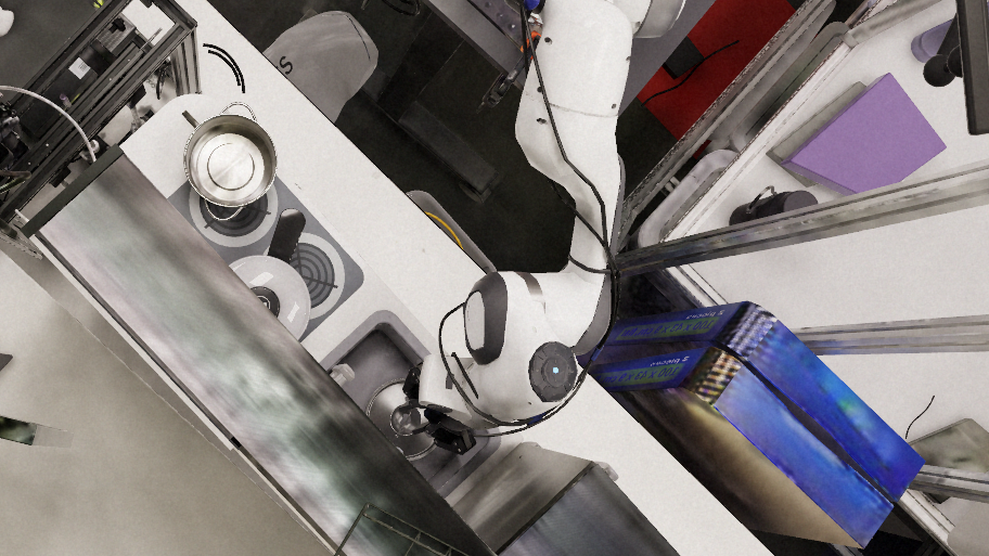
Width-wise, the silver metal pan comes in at 0.13 meters.
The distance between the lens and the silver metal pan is 1.69 meters.
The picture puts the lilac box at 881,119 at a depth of 2.41 meters.
